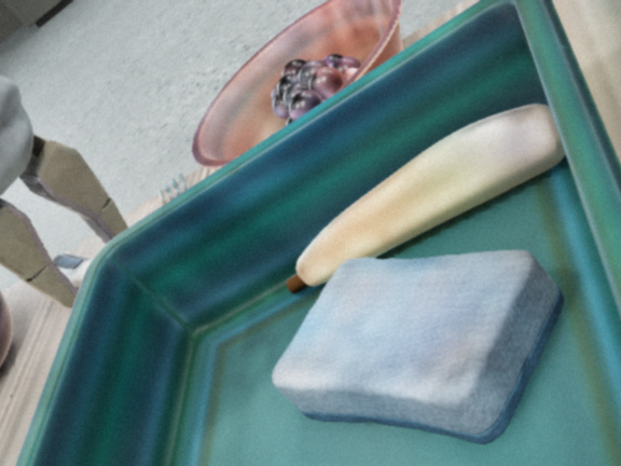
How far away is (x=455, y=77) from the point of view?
17.21 inches

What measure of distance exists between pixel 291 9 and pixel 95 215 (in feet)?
6.230

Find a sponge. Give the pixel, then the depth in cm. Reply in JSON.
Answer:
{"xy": [474, 341], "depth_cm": 33.9}

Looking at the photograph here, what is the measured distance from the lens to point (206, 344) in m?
0.515

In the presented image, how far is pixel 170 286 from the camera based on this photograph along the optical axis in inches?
20.25

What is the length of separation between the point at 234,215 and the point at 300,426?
0.403ft

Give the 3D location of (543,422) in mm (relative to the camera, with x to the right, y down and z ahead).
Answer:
(79, 64, 329)

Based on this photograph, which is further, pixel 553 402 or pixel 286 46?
pixel 286 46

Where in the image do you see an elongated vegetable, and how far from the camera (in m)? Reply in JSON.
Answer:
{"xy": [376, 217], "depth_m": 0.447}

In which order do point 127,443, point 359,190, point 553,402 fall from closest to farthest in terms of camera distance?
point 553,402, point 127,443, point 359,190

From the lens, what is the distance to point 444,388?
33.2cm

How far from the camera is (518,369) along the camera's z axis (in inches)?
13.49

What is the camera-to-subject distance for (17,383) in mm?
651

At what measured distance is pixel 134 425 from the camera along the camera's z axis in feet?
1.488

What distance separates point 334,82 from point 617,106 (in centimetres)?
18.1

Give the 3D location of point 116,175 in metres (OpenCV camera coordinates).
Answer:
(-0.479, -0.143, 2.379)

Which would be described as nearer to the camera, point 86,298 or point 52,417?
point 52,417

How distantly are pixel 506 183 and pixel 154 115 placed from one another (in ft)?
7.147

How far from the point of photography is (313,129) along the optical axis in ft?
1.500
